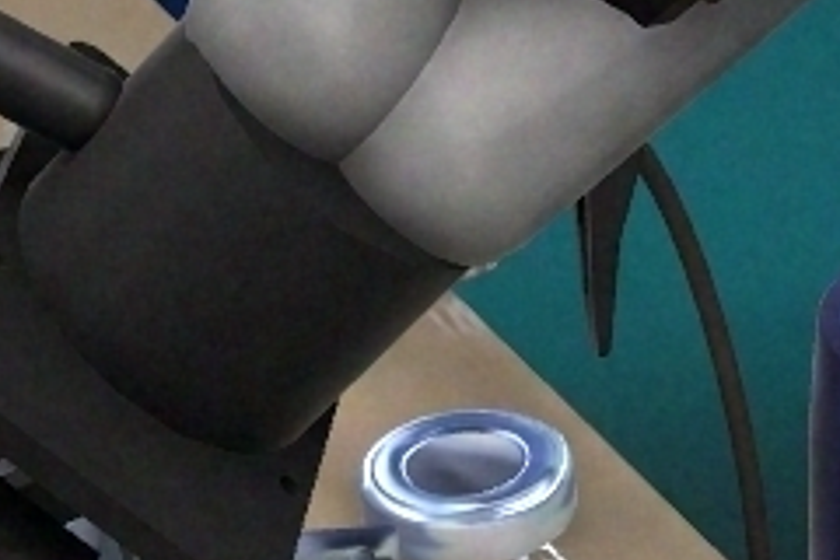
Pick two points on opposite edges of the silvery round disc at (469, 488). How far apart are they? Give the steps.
Actual size ~ 5.8 cm
Edge pixels: (360, 498), (573, 479)
Apparent size = sqrt((573 - 360)**2 + (498 - 479)**2) = 214 px
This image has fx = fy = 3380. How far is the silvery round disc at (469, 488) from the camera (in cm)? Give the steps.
Distance from the camera = focal length * actual size / apparent size = 3380 * 5.8 / 214 = 91.6 cm
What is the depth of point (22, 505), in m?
0.507
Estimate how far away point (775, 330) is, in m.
2.457
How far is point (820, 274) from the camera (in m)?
2.520
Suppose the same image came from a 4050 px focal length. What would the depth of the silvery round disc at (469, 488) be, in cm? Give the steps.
Distance from the camera = focal length * actual size / apparent size = 4050 * 5.8 / 214 = 109.8 cm
